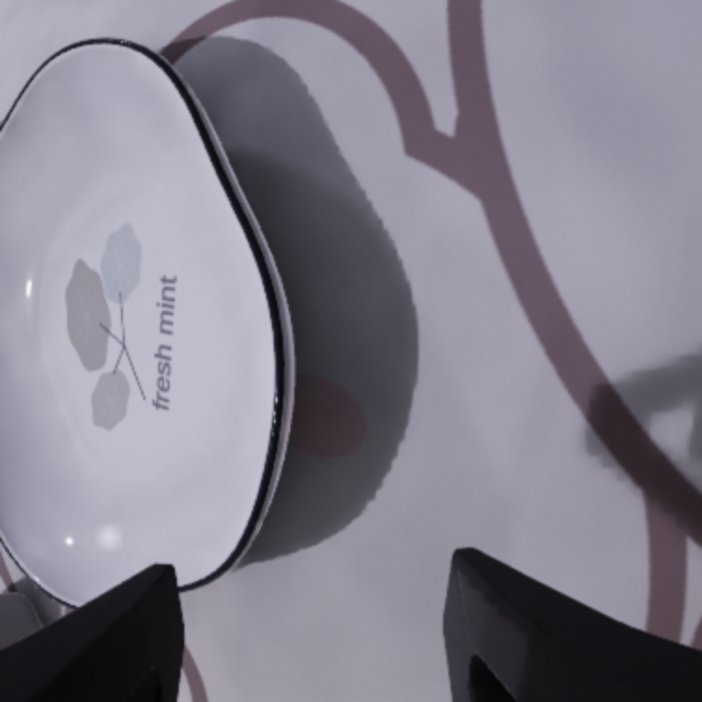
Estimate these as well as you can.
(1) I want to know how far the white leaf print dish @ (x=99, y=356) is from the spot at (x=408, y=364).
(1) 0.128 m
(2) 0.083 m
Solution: 1
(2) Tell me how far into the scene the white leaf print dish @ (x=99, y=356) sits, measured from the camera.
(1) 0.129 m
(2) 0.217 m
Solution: 2
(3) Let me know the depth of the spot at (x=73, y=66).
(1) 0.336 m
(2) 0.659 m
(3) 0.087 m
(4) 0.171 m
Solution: 4
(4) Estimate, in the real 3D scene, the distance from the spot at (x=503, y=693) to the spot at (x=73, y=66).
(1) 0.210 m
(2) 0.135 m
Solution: 1
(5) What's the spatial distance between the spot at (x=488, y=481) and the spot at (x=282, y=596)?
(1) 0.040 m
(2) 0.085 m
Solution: 2
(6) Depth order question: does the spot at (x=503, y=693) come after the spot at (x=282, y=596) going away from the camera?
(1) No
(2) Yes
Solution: 1
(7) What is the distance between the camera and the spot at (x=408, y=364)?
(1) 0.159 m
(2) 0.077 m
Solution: 1
